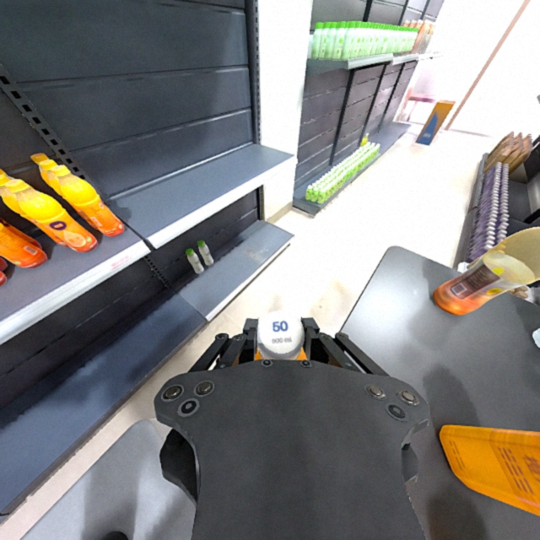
After a 13 centimetres push forward along its pointing axis, is the end effector still shy of the yellow capped drink bottle at [483, 281]? True or false?
Answer:
true
What does the arm have to do, in the gripper's frame, to bring its fingertips to the orange juice bottle at [472, 456]? A rough figure will do. Spell it out.
Answer:
twenty-three centimetres to the right, then nineteen centimetres down, then five centimetres forward
How much do the fingers need to go left or right to get in line with the yellow capped drink bottle at [483, 281]? A rough figure will do. Spell it out.
Answer:
thirty-six centimetres to the right
